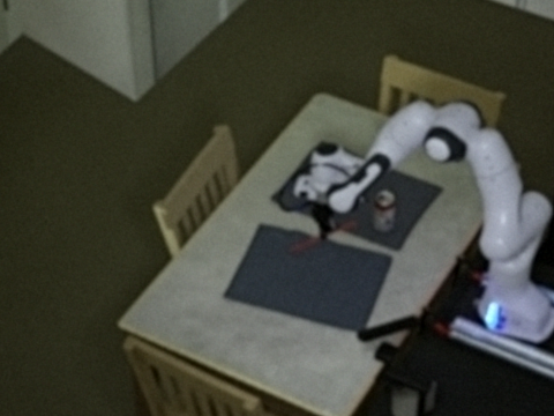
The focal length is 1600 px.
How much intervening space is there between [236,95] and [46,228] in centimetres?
103.9

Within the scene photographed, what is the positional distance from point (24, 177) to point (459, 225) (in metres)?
2.004

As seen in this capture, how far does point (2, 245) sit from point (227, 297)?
4.955ft

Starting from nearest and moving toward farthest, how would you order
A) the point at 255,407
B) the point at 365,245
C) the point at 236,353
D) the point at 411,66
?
the point at 255,407 < the point at 236,353 < the point at 365,245 < the point at 411,66

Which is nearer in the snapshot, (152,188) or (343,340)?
(343,340)

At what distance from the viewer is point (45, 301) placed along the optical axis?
5733 millimetres

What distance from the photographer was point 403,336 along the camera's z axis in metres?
4.606

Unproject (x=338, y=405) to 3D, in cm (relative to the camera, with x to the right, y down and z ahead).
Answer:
(17.1, 54.4, 442.4)

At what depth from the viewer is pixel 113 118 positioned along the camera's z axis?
21.180 ft

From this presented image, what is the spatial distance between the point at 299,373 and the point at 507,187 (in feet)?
2.584

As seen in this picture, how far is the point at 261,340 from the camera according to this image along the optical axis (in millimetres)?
4596

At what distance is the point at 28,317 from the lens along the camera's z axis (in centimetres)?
567.7

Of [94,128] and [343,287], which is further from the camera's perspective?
[94,128]

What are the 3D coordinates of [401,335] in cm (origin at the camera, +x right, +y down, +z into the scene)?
(35.7, 36.7, 460.8)

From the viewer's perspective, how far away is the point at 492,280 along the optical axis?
452.2 centimetres

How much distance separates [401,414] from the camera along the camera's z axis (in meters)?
4.423

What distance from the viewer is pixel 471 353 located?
459.7 cm

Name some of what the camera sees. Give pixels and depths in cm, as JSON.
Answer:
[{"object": "chair", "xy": [221, 415], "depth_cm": 447.8}, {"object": "can", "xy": [386, 216], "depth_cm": 485.4}, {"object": "blue placemat", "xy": [351, 277], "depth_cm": 477.1}]
